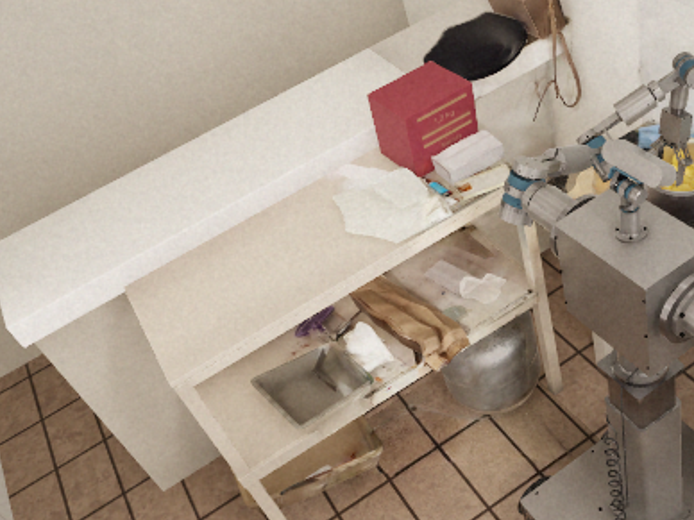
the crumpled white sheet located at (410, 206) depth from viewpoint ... 2.36 meters
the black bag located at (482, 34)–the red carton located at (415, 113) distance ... 0.55 meters
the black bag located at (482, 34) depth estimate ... 2.74 meters
